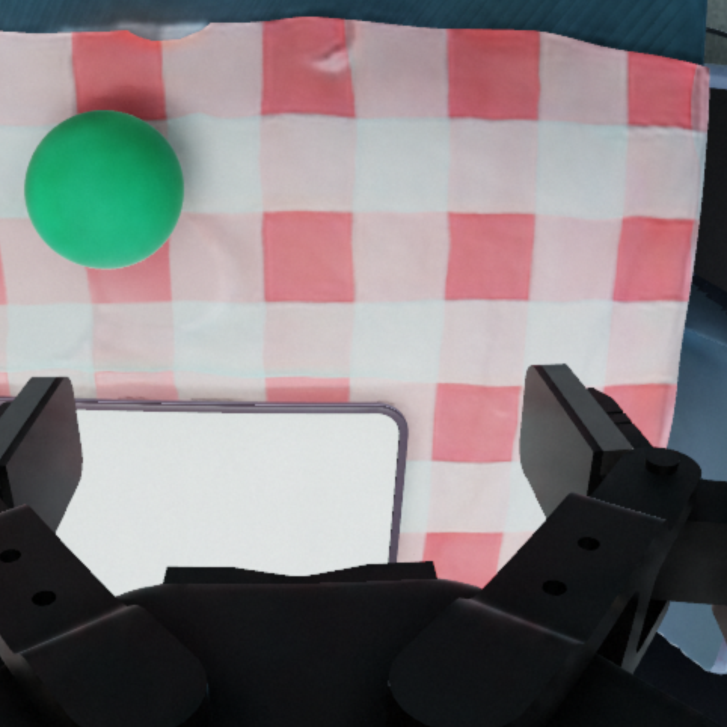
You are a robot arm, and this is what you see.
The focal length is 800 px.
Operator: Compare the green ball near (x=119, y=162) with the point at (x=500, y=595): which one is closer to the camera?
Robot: point at (x=500, y=595)
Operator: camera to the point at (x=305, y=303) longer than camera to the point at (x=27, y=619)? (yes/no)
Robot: yes
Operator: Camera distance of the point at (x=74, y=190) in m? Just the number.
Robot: 0.267
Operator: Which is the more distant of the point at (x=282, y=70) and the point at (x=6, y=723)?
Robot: point at (x=282, y=70)
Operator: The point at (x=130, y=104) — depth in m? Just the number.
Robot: 0.313
